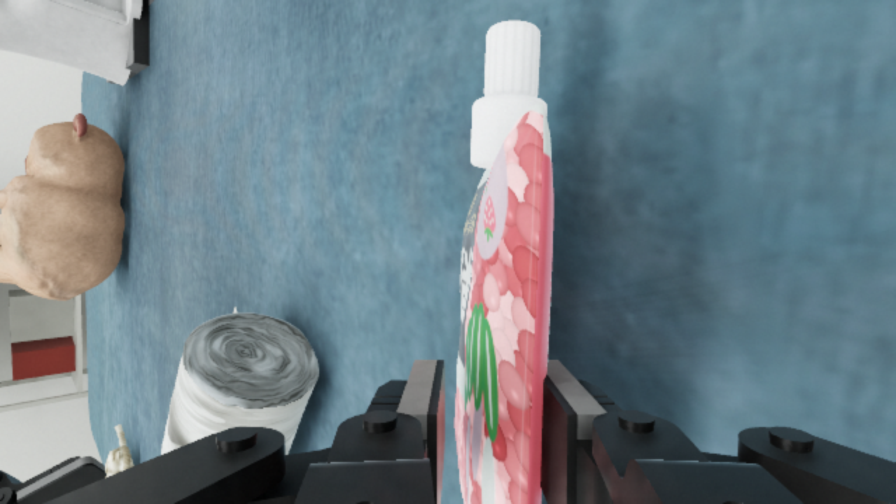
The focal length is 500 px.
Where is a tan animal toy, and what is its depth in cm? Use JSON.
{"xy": [59, 196], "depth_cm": 58.9}
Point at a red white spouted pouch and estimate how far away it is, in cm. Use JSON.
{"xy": [483, 410], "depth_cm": 10.1}
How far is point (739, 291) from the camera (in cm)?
11.6
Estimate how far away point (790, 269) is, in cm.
10.8
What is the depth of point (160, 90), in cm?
50.8
